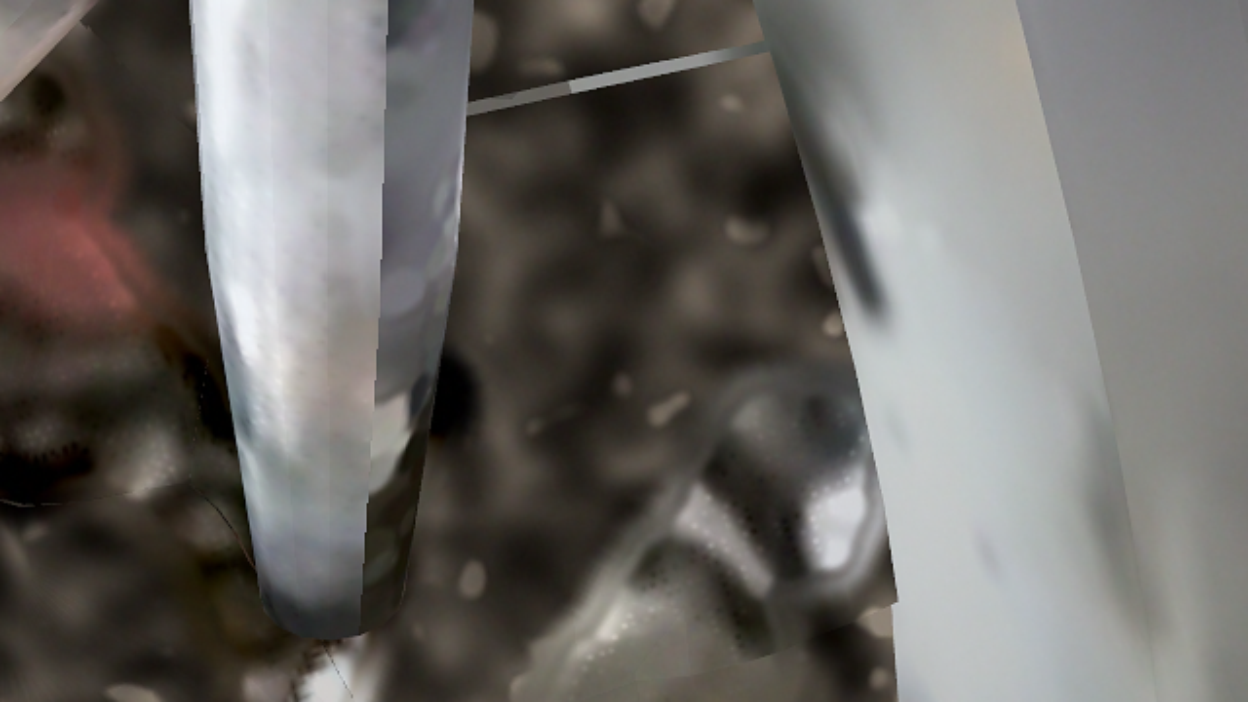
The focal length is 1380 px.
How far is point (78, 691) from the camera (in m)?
0.124
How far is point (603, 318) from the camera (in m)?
0.116
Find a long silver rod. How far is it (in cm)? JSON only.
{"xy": [312, 254], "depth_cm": 9.1}
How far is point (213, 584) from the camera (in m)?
0.121
